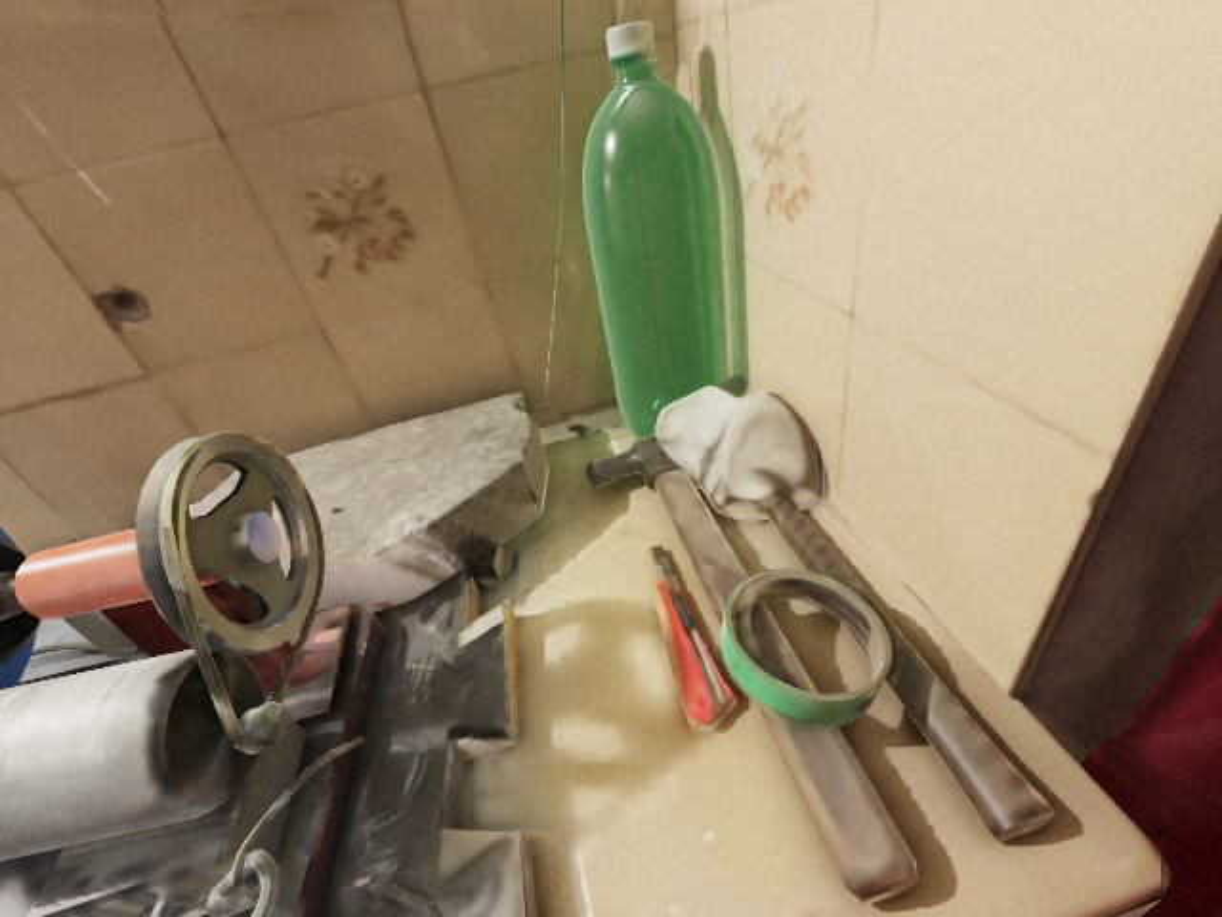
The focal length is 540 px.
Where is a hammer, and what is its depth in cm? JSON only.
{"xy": [860, 841], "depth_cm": 22.6}
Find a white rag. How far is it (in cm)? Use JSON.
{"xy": [707, 425], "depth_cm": 44.9}
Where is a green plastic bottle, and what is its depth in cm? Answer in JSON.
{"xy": [676, 295], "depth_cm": 42.4}
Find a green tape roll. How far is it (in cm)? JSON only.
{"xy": [842, 602], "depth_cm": 31.7}
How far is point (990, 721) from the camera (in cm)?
27.2
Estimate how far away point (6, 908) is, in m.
0.249
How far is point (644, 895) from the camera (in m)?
0.244
